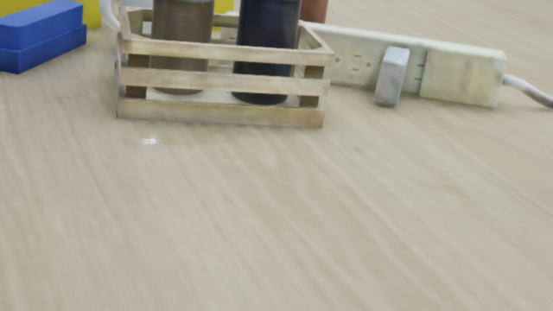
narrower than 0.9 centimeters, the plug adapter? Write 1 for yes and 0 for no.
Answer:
0
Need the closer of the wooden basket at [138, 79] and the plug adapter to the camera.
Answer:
the wooden basket
